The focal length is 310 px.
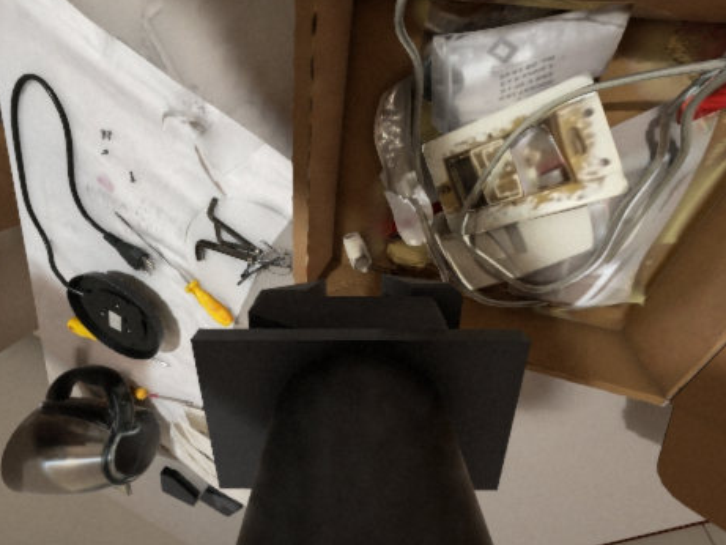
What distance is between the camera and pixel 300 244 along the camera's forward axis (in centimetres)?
23.4

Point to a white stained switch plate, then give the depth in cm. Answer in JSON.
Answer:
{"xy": [569, 144], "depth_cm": 18.2}

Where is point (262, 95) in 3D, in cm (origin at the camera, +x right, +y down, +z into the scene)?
(-8.5, -14.9, 24.0)

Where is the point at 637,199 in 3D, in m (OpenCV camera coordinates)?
(0.184, -0.052, 0.217)

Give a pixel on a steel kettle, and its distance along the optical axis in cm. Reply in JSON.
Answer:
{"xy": [79, 427], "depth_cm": 52.4}

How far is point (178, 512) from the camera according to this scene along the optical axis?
2.984 feet

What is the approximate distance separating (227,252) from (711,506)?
16.62 inches

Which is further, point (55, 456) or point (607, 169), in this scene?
point (55, 456)

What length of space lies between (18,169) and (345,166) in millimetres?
414

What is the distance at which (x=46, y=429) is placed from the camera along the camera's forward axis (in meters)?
0.52

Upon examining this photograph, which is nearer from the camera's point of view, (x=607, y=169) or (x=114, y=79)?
(x=607, y=169)

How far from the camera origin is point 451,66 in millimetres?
179

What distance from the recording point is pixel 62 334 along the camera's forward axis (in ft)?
1.78

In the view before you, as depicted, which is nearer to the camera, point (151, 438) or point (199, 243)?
point (199, 243)

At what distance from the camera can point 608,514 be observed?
1.398ft

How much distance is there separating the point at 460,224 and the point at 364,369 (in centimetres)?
15.4

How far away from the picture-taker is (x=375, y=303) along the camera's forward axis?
0.388 ft

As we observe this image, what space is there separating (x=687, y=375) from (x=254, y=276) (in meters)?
0.36

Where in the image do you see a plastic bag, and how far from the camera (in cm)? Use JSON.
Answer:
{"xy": [531, 41], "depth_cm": 16.1}

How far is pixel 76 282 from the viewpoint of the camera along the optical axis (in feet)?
1.31
